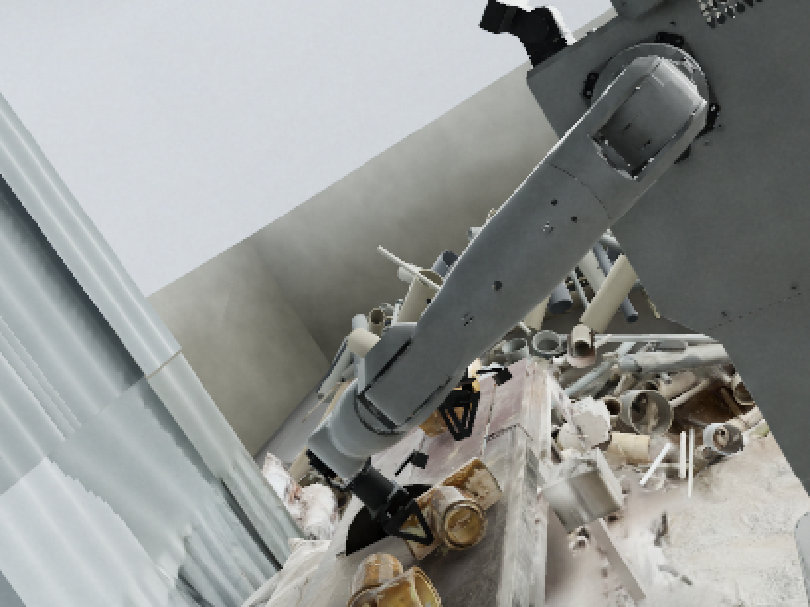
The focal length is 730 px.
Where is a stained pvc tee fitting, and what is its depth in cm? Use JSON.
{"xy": [459, 524], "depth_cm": 125.8}
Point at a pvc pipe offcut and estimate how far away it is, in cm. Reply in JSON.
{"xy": [656, 410], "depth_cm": 266.2}
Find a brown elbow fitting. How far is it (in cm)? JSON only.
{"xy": [382, 602], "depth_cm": 101.5}
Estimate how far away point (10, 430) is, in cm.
151.6
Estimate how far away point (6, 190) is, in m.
1.997
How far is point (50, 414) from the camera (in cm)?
168.9
